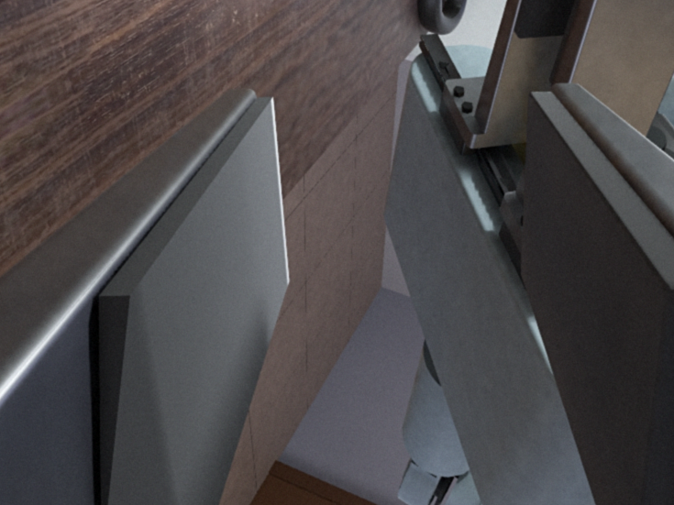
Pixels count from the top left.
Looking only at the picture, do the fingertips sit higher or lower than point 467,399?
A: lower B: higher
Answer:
B
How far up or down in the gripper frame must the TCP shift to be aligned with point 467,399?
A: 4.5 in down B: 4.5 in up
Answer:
A
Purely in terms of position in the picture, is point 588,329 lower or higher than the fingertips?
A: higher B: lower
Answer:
B
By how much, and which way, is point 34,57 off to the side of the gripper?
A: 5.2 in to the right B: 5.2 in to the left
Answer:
B
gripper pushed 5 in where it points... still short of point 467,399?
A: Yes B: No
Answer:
B
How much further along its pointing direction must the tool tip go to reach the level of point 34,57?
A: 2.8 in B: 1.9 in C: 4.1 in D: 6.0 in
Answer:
D
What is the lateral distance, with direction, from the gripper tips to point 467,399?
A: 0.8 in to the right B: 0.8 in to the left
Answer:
A
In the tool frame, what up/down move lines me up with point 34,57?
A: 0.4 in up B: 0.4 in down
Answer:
B
